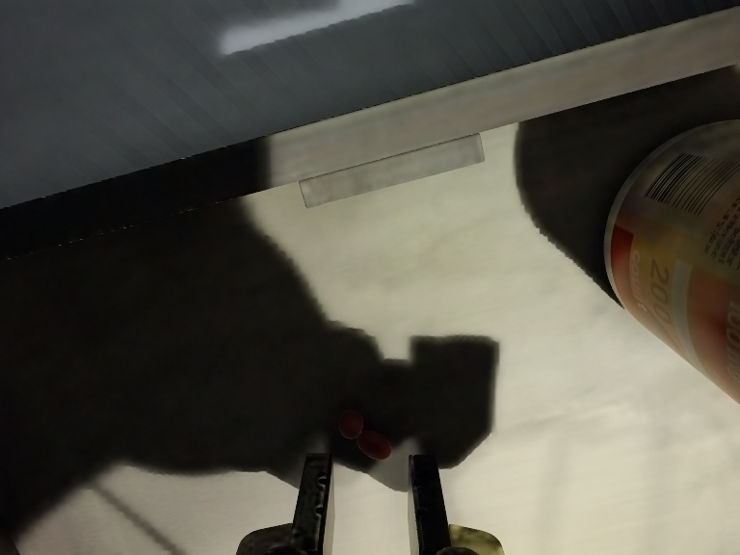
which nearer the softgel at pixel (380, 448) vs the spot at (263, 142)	The spot at (263, 142)
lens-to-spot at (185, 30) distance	0.138 metres
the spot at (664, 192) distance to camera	0.122 metres
